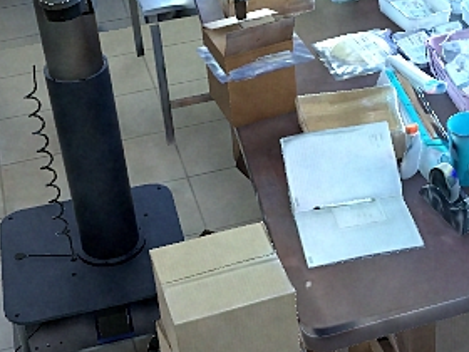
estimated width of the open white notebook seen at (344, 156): 25 centimetres
